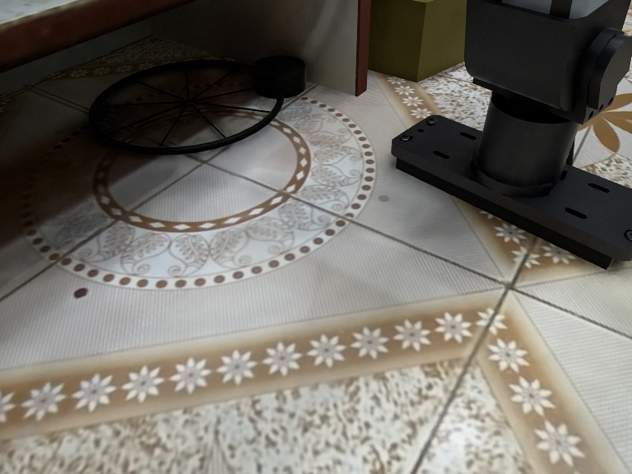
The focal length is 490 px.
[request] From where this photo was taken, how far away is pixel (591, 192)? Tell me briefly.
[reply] Its depth is about 14 in.
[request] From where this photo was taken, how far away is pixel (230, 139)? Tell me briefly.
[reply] Its depth is about 18 in.
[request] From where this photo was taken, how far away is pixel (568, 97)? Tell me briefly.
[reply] Its depth is about 11 in.
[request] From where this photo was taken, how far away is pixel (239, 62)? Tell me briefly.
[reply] Its depth is about 23 in.
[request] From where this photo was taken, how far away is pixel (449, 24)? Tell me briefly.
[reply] Its depth is about 21 in.
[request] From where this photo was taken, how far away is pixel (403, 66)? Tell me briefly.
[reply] Its depth is about 22 in.
